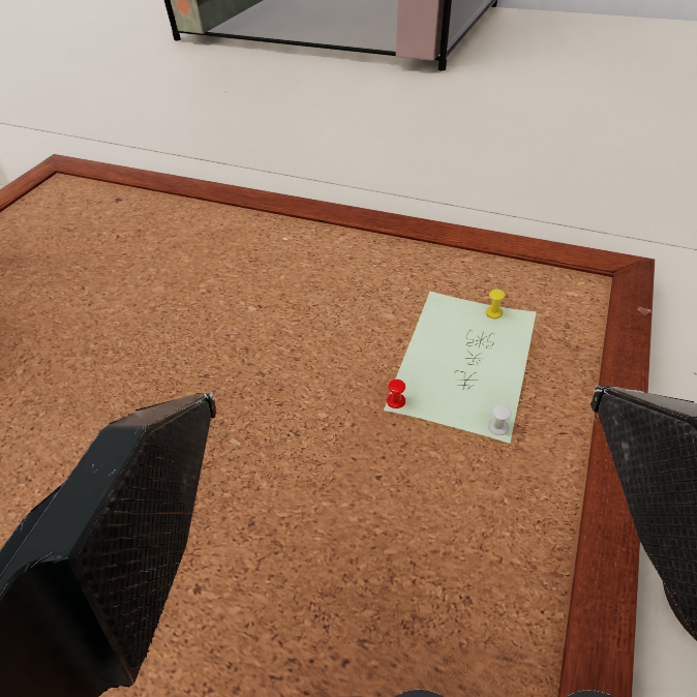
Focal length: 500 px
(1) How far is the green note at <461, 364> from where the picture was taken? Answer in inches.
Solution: 8.5 inches
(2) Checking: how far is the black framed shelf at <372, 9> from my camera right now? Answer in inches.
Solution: 22.9 inches
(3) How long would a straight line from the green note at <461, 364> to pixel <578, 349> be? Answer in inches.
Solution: 2.1 inches
